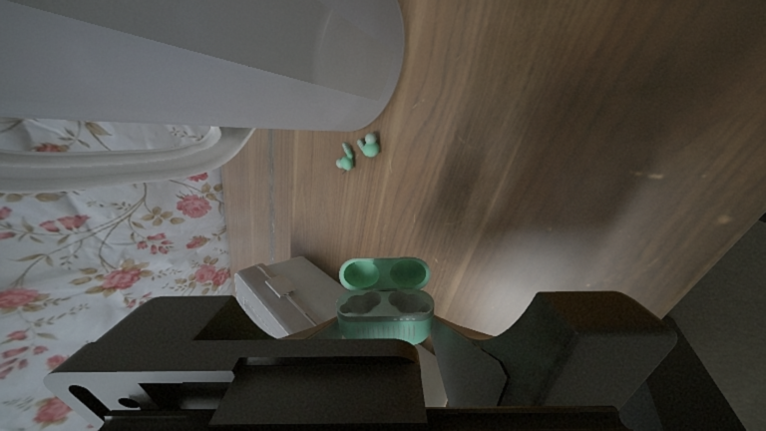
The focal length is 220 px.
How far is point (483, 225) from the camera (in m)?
0.183
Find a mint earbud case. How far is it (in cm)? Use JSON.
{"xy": [386, 307], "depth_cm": 13.1}
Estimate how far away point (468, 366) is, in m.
0.086
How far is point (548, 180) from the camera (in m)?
0.150
